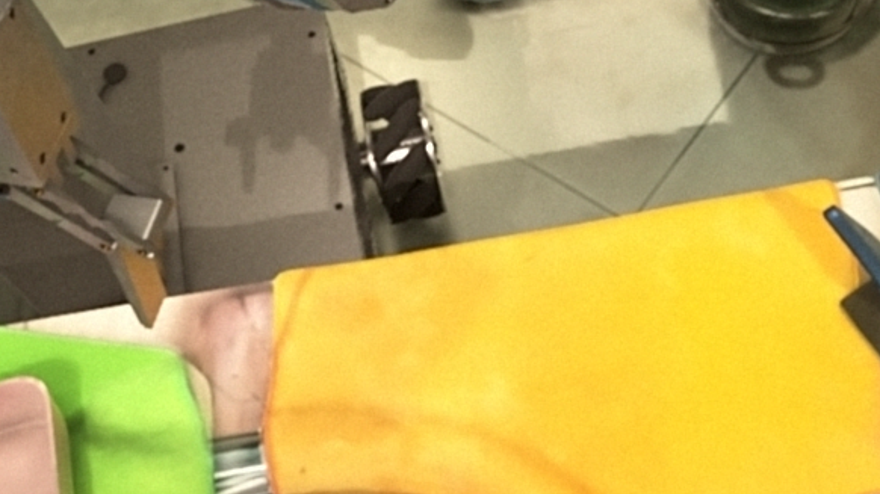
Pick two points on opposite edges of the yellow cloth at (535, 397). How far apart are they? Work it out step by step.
Actual size ≈ 34.6 cm
Endpoints: (261, 444), (863, 341)
Size in pixels = √((863 − 261)² + (444 − 341)²) = 611 px
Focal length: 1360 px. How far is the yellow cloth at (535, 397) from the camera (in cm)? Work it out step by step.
Depth = focal length × actual size / size in pixels = 1360 × 34.6 / 611 = 77.0 cm
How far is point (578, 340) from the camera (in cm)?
78.8
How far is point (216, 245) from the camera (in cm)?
145.8
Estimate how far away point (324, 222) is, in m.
1.456
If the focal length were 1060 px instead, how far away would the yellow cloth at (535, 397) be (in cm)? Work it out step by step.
Depth = focal length × actual size / size in pixels = 1060 × 34.6 / 611 = 60.0 cm
